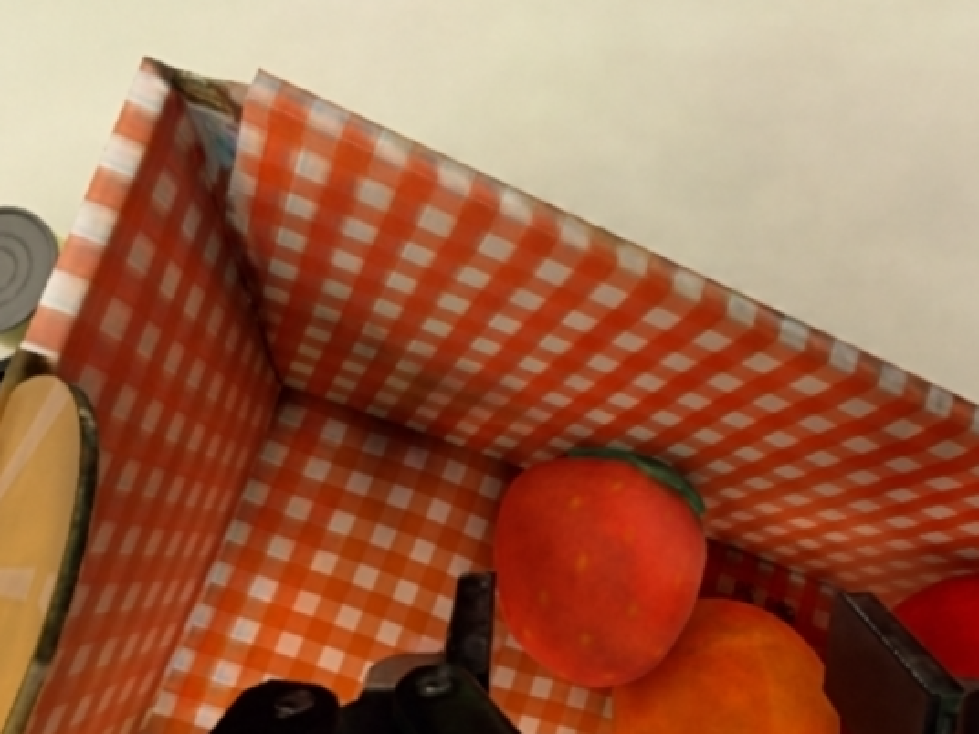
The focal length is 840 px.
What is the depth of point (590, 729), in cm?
21.7
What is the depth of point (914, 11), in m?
0.315
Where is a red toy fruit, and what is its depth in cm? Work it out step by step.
Pixel: (625, 592)
Edge pixels: (594, 686), (604, 449)
Size in pixels = √((604 - 594)² + (686 - 449)²) = 237 px
True size ≈ 5.2 cm
Depth = focal length · true size / size in pixels = 840 · 5.2 / 237 = 18.4 cm
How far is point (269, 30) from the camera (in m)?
0.350
